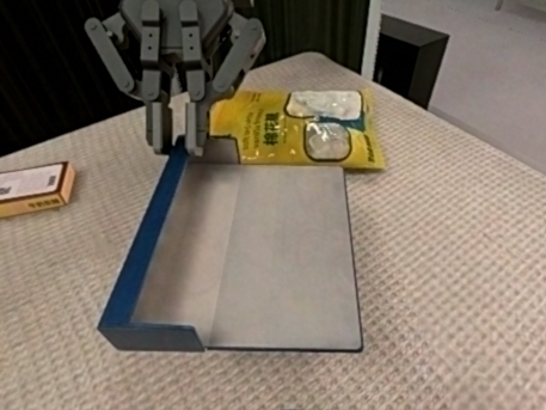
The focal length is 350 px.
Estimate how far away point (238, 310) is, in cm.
21.2
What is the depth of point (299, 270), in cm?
23.2
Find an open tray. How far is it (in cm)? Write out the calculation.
Location: (232, 259)
Endpoints: (132, 242), (352, 244)
Span in the image = √((352 - 132)² + (244 - 242)²) = 220 px
True span ≈ 14.2 cm
Distance = focal length × true span / span in the image = 350 × 14.2 / 220 = 22.6 cm
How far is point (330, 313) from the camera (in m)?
0.212
